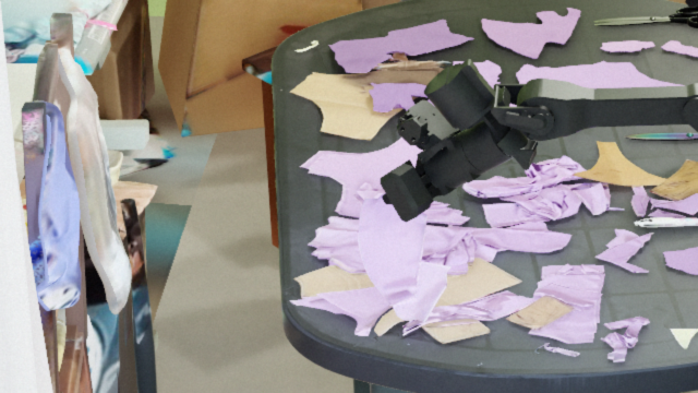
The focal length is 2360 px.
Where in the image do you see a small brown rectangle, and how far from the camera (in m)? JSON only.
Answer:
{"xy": [543, 311], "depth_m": 3.144}

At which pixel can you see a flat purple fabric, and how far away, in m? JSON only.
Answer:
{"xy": [429, 34], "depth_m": 4.019}

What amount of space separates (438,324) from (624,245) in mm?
352

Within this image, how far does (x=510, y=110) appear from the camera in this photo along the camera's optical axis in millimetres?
2783

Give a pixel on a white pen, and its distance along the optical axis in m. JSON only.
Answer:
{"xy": [666, 222], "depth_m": 3.386}

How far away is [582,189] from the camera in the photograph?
3.502m

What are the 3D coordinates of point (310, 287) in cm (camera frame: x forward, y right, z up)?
(321.3, -5.3, -12.4)

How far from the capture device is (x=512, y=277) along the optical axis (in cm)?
325.1

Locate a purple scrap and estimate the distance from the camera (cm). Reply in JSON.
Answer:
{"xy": [529, 42], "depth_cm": 397.1}

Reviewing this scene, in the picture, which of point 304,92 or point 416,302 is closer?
point 416,302

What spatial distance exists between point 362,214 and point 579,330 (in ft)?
1.129

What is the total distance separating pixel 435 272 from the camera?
2986 mm

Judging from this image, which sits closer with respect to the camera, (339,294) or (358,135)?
(339,294)

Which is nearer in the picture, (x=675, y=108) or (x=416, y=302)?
(x=675, y=108)

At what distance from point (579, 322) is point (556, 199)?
1.225 feet

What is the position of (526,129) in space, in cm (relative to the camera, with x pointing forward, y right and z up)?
(279.1, 20.9, 7.9)

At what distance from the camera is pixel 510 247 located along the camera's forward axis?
3337 mm

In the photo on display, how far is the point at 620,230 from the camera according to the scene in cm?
336.7

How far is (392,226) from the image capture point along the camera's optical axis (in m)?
2.958

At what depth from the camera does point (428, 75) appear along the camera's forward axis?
3.879 metres

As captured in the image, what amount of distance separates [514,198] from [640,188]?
0.191 m
